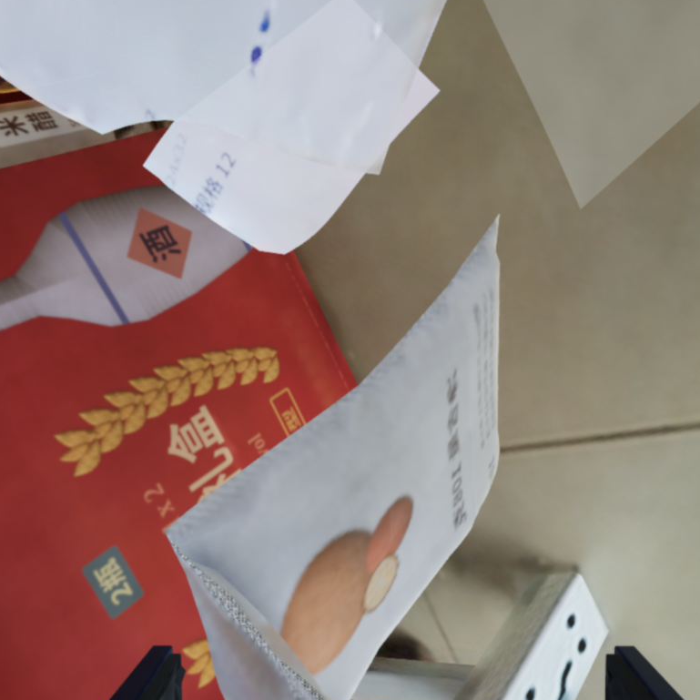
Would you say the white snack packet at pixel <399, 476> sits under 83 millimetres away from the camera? no
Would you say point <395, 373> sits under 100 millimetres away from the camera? no
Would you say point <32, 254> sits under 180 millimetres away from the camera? no
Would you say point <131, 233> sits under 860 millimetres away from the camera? yes
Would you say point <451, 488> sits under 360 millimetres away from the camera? yes
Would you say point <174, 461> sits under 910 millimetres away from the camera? yes
